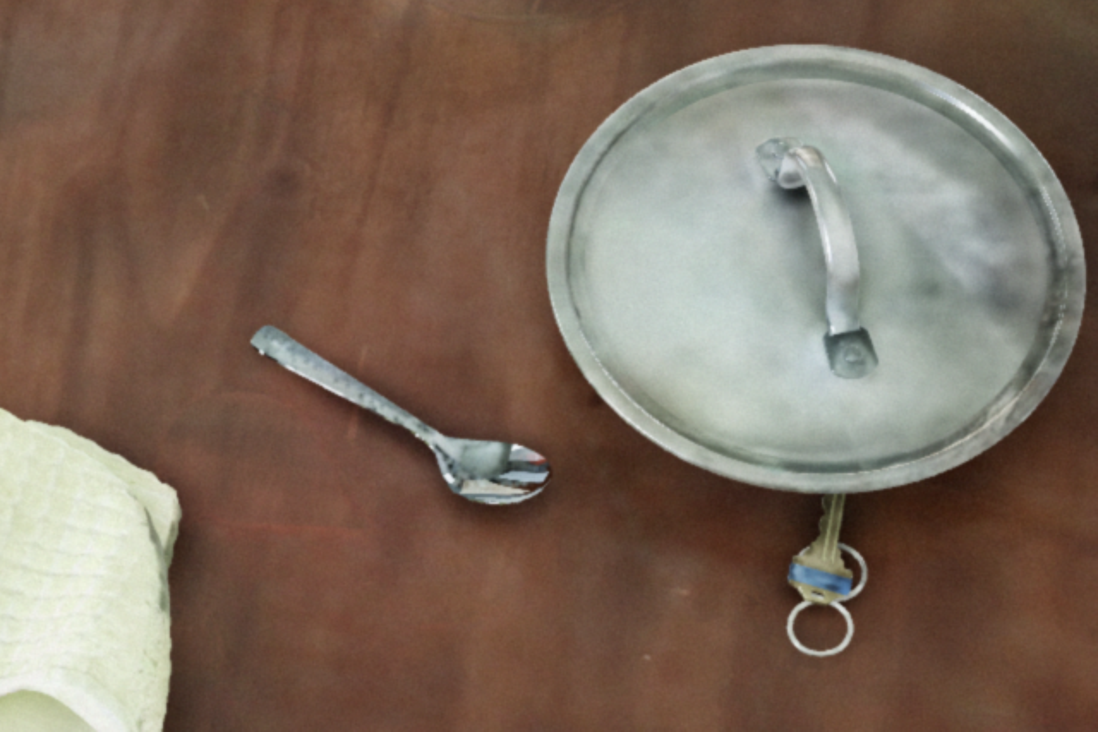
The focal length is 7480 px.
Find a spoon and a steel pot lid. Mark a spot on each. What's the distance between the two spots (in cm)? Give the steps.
Spoon: pixel (527, 470), depth ~ 267.8 cm
Steel pot lid: pixel (843, 240), depth ~ 265.2 cm
Difference in the image plane ~ 13.8 cm
Depth difference = 267.8 - 265.2 = 2.6 cm
Distance = sqrt(difference in the image plane**2 + depth difference**2) = sqrt(13.8**2 + 2.6**2) = 14.0 cm
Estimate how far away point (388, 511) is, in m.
2.684
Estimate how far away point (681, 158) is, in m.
2.727
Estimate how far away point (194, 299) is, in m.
2.743
